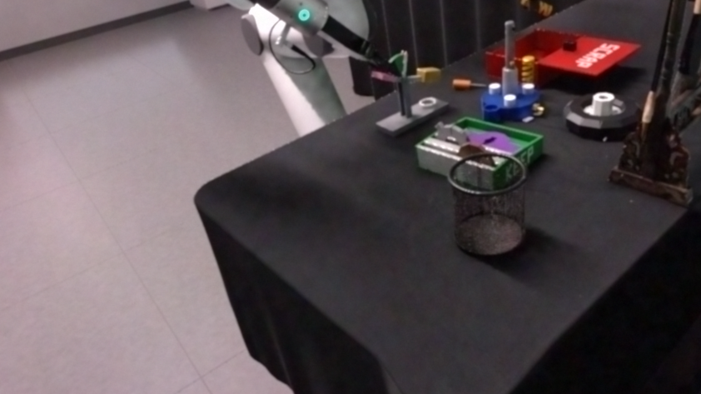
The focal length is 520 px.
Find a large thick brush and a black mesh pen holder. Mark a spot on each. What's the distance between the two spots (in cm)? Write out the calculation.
Large thick brush: pixel (689, 70), depth ≈ 65.6 cm
Black mesh pen holder: pixel (479, 242), depth ≈ 60.4 cm
Gap in the image plane ≈ 34.5 cm
Depth gap = 65.6 − 60.4 = 5.2 cm
Straight-line distance = √(gap in the image plane² + depth gap²) = √(34.5² + 5.2²) = 34.9 cm
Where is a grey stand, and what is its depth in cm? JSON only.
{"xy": [413, 117], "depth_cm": 92.2}
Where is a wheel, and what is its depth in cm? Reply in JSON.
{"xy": [599, 118], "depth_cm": 79.7}
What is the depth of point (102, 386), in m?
1.481
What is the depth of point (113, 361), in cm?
155.3
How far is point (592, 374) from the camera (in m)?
0.620
